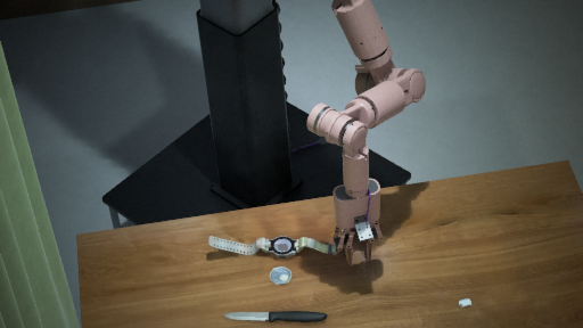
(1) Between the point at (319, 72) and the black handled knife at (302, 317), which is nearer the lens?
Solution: the black handled knife at (302, 317)
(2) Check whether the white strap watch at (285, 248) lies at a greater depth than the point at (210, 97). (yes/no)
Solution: no
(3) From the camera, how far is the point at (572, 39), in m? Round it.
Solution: around 4.3 m
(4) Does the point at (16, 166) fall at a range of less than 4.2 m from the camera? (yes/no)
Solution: yes
